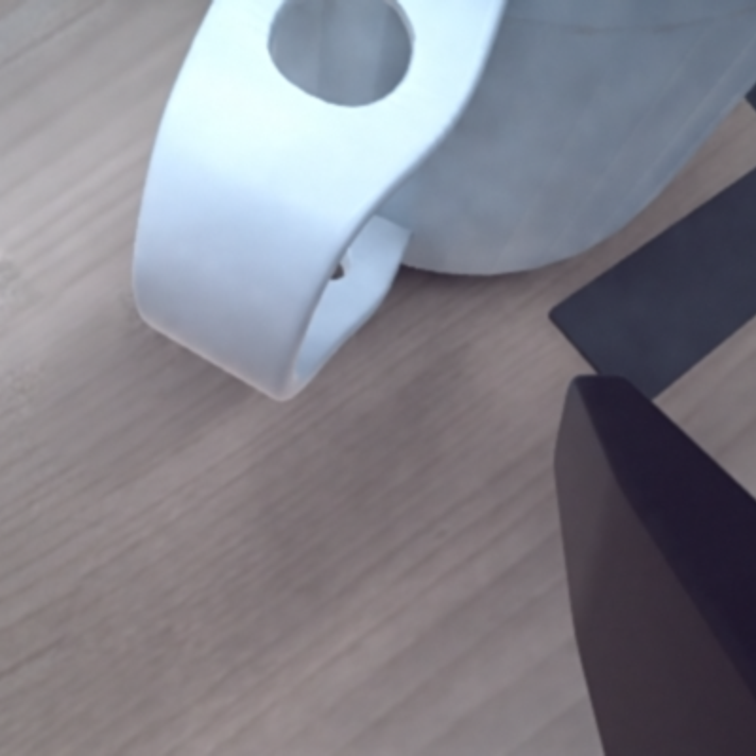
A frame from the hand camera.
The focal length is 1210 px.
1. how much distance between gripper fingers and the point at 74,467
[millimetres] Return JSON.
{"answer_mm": 100}
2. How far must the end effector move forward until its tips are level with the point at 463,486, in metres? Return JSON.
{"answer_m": 0.062}
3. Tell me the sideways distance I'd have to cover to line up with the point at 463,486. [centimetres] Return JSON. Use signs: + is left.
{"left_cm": -3.2}
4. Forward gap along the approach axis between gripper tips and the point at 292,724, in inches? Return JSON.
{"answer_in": 1.2}
